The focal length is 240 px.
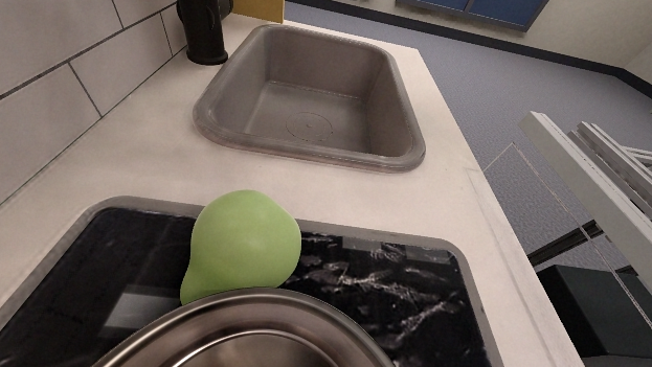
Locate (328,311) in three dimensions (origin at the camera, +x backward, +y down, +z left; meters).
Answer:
(-0.077, 0.041, -0.001)

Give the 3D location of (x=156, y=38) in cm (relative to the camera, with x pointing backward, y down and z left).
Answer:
(-20.0, -12.0, 13.9)

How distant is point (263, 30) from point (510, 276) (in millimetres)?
338

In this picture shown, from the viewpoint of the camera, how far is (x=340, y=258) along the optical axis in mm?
120

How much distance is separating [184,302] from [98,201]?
3.06 inches

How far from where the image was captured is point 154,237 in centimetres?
11.1

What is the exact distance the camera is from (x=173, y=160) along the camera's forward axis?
0.147 meters

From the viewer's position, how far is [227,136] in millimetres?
161

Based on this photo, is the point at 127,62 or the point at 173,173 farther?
the point at 127,62

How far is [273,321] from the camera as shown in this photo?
0.094 metres

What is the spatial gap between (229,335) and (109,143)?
0.137 meters

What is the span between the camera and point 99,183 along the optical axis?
129mm

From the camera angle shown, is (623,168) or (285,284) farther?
(623,168)

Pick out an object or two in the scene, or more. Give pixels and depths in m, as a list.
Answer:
- green pear (244,229): 0.077 m

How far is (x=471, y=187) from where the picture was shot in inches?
7.08

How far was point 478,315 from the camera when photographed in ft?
0.373

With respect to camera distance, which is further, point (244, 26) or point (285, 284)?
point (244, 26)

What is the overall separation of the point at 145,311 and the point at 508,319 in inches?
6.38
